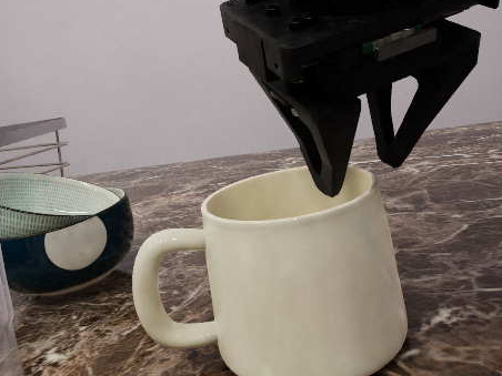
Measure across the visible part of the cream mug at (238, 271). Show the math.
Real size ≈ 12.7 cm
Opposite edges: (133, 271), (397, 271)
Apparent size = 397 - 133 = 264 px
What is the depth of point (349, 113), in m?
0.192
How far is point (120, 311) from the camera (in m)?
0.338
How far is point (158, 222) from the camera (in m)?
0.521
